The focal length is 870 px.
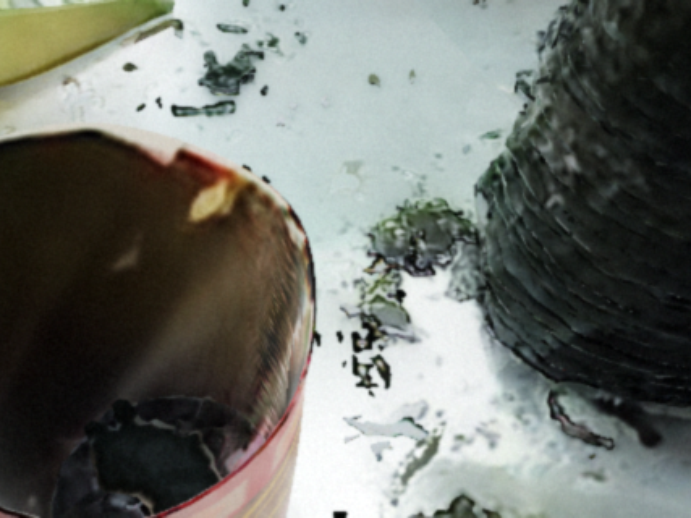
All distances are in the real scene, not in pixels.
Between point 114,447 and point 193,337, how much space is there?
65 mm

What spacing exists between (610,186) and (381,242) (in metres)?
0.183

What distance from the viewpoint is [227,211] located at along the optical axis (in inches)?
14.23

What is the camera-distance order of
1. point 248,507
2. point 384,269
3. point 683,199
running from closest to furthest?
point 248,507
point 683,199
point 384,269

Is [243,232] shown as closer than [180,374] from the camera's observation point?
Yes

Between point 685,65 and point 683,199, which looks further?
point 683,199

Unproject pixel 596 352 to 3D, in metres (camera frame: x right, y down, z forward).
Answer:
(0.138, 0.051, 0.473)

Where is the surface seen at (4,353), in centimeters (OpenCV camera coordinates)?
(-15.0, 4.2, 38.5)

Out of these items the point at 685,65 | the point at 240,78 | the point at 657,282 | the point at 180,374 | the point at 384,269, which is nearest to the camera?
the point at 685,65

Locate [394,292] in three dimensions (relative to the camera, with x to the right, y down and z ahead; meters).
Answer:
(0.030, 0.021, 0.537)

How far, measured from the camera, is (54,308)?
1.314 feet

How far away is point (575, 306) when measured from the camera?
1.526ft

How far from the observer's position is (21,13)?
0.606 m

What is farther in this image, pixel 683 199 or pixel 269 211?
pixel 683 199

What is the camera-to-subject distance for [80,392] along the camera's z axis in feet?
1.459

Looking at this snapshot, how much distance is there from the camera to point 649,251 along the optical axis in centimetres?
42.0

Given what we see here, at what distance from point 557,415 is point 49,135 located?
0.308 metres

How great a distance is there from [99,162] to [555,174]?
22.6cm

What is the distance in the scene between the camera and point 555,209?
452mm

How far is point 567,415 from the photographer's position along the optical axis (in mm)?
489

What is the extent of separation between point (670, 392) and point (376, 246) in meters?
0.199

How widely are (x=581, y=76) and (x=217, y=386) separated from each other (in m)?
0.247

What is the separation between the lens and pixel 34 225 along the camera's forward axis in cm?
37.1
